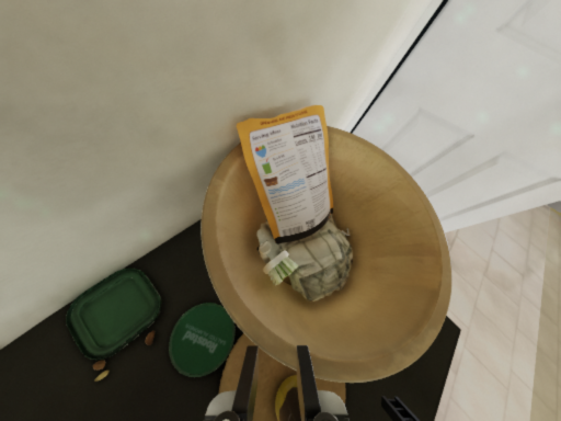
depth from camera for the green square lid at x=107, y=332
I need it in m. 0.237 m
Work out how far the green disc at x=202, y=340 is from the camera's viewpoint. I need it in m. 0.253 m
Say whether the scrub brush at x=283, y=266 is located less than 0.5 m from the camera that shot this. Yep
